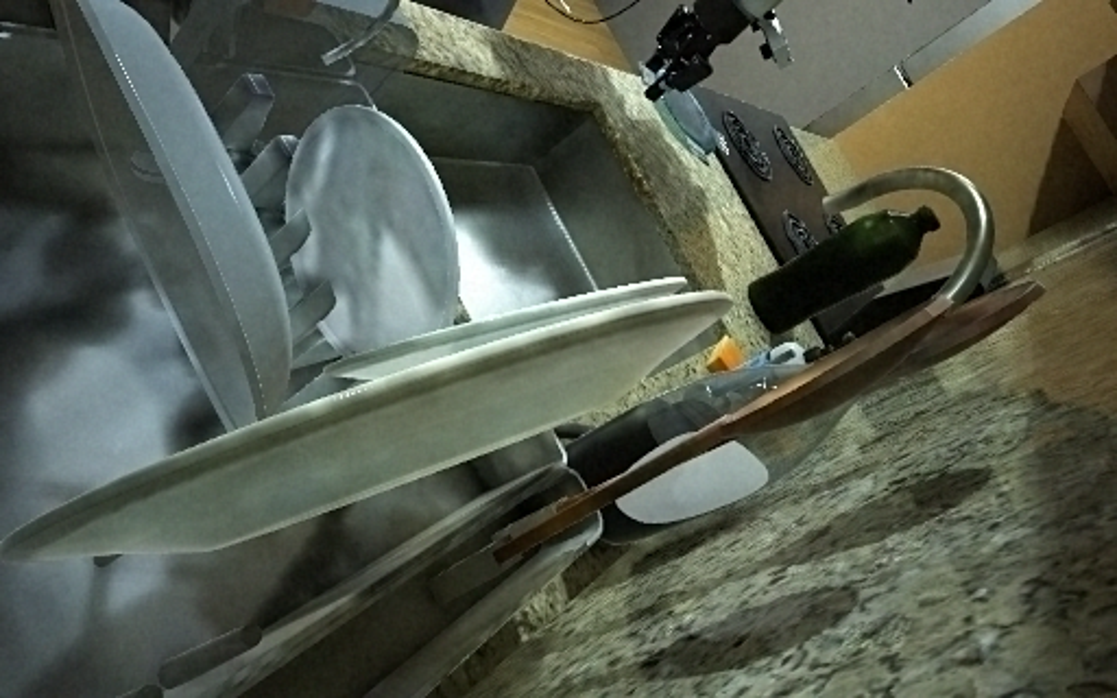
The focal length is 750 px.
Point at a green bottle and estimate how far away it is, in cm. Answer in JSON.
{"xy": [812, 284], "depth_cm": 112.1}
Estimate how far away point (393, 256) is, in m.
0.35
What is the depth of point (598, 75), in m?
1.15
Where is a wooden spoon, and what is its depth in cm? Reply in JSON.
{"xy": [895, 337], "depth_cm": 27.8}
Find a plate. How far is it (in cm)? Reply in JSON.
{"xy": [219, 489], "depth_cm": 18.0}
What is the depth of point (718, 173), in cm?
139.2
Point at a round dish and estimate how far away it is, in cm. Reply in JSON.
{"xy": [134, 75], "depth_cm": 24.7}
